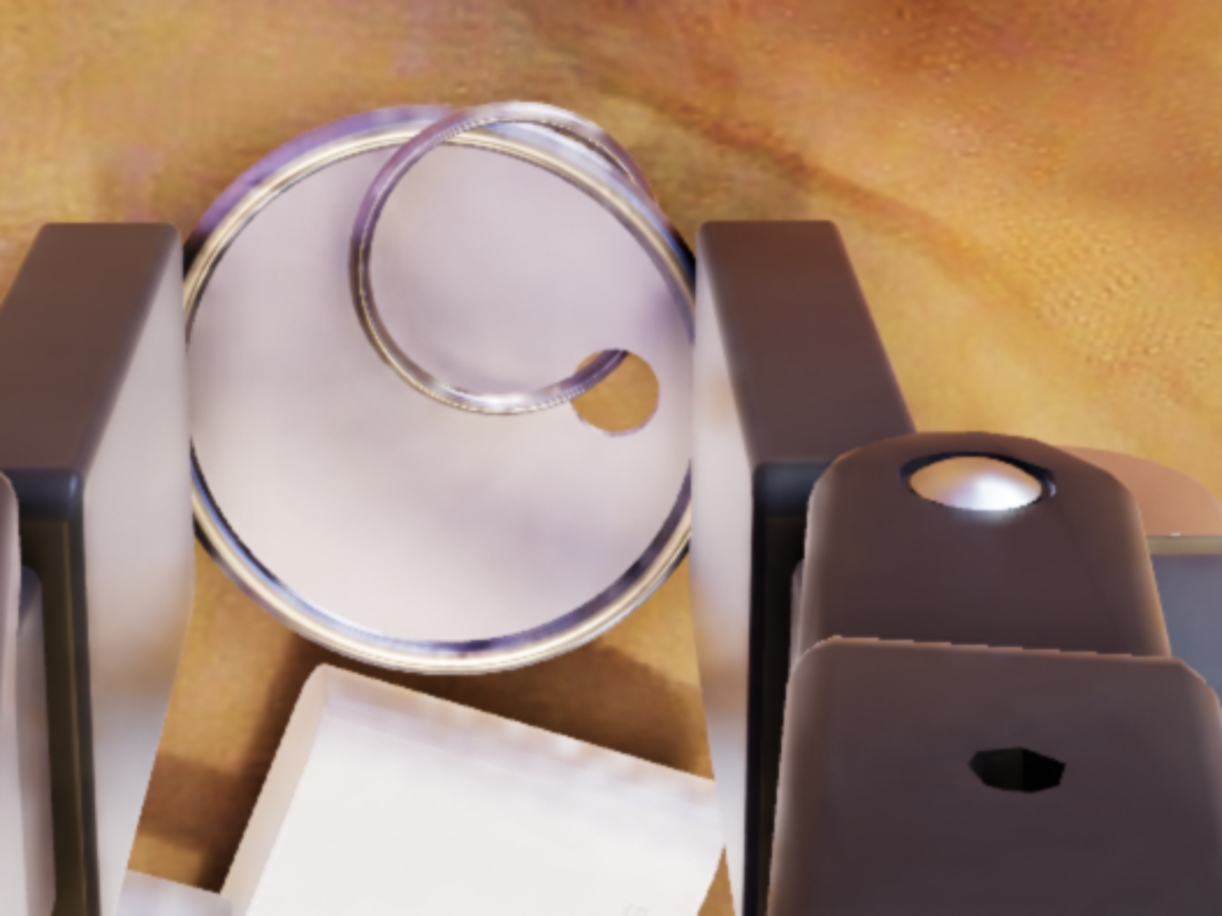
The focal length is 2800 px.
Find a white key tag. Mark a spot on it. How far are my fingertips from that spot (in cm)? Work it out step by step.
Where the fingertips would meet: pixel (441, 411), depth ≈ 14.6 cm
White key tag: pixel (314, 355), depth ≈ 14.4 cm
Forward = object depth − fingertip depth = 14.4 − 14.6 = -0.2 cm
Right of the fingertips ≈ -0.7 cm
Down from the fingertips ≈ -0.3 cm
Straight-line distance = √(forward² + right² + down²) = √((-0.2)² + (-0.7)² + (-0.3)²) = 0.8 cm
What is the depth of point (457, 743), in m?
0.166
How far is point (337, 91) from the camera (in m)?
0.159
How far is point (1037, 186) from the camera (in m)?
0.152
